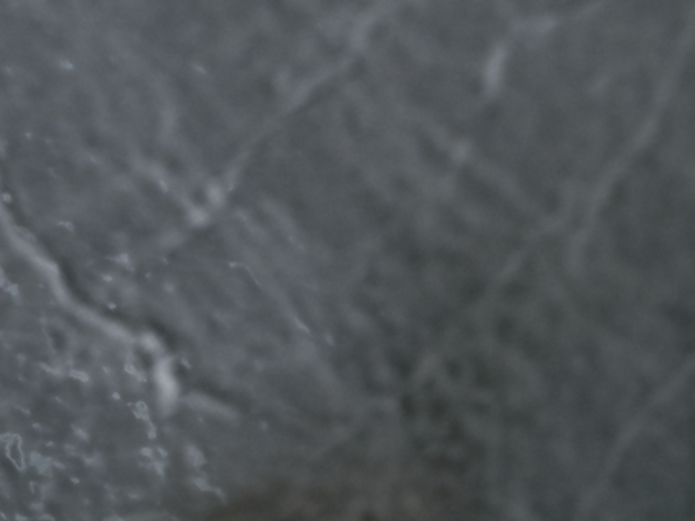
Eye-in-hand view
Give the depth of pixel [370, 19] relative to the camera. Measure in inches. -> The camera is 3.4 inches from pixel [370, 19].
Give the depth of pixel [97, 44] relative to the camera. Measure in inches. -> The camera is 3.4 inches from pixel [97, 44].
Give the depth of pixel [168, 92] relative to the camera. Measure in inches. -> The camera is 3.4 inches from pixel [168, 92].
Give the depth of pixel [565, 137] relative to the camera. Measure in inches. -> The camera is 3.5 inches from pixel [565, 137].
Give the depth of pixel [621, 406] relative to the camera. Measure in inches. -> The camera is 3.6 inches from pixel [621, 406].
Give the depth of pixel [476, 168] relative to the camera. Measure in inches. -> The camera is 3.5 inches from pixel [476, 168].
